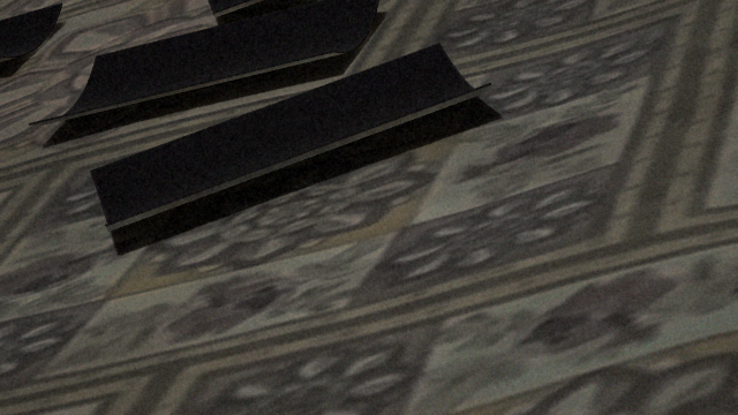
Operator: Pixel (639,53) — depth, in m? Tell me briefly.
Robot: 0.471 meters.
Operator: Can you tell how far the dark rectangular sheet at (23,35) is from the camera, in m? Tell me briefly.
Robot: Around 0.677 meters.
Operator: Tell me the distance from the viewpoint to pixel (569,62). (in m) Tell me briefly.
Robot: 0.486 meters or so.
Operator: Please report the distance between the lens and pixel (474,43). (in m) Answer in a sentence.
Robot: That's 0.528 meters.
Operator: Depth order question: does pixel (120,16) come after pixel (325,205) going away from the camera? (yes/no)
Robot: yes
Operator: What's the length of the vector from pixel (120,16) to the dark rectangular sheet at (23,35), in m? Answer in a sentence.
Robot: That's roughly 0.031 meters.
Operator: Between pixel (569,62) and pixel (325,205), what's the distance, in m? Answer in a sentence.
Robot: The distance is about 0.072 meters.
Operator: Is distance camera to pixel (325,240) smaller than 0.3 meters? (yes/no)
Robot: no
